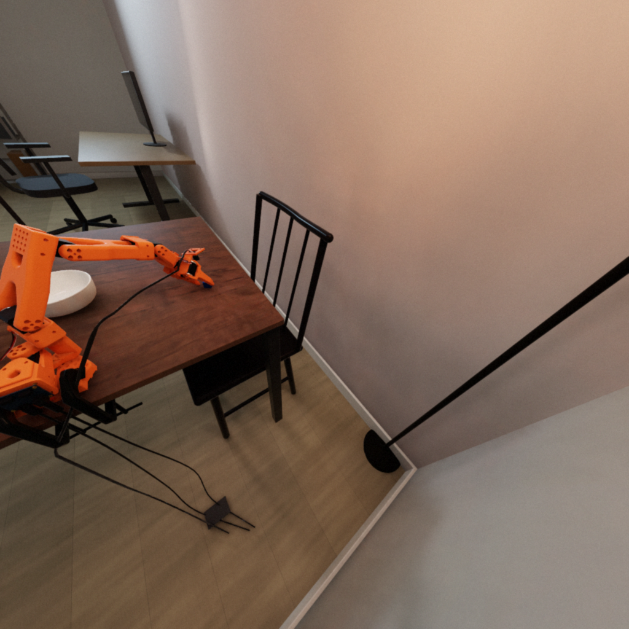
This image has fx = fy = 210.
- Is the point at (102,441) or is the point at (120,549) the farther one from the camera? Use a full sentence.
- Comparing the point at (102,441) with the point at (120,549), the object at greater depth is the point at (102,441).
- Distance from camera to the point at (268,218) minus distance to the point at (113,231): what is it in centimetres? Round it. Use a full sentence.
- The range offset of the point at (268,218) beyond the point at (113,231) is 38 cm.
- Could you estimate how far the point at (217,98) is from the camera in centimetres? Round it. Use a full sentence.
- The point at (217,98) is at a depth of 111 cm.
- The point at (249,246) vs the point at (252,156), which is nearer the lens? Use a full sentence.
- For the point at (249,246) versus the point at (252,156), closer to the camera is the point at (252,156).
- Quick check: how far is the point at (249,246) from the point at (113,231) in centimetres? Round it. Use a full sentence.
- The direct distance between the point at (249,246) and the point at (113,231) works out to 85 cm.
